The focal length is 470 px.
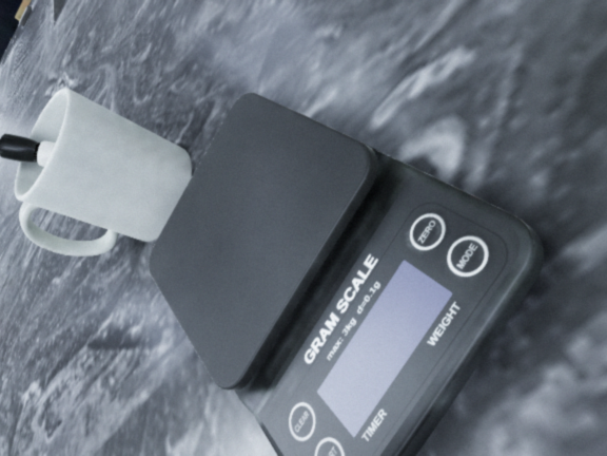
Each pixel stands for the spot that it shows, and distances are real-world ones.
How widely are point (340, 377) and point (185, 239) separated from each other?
12.9 cm

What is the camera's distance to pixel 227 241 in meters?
0.24

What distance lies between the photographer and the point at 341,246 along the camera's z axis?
0.20m

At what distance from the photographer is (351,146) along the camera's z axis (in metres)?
0.20

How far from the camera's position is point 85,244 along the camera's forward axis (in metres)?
0.37

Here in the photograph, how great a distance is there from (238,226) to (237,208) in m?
0.01

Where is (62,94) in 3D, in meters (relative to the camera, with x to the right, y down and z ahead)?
(-0.164, -0.091, 0.314)

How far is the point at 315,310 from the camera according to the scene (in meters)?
0.21

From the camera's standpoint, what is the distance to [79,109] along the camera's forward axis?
291 mm

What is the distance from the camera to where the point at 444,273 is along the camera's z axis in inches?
6.77

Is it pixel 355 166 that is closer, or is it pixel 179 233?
pixel 355 166

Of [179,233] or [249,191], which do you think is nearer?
[249,191]

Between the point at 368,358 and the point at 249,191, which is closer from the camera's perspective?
the point at 368,358

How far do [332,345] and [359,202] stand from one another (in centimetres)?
6.0

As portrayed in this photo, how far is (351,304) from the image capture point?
195 millimetres

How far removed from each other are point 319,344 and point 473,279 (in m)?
0.07

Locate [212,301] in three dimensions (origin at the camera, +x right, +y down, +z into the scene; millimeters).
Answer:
(-46, 37, 235)
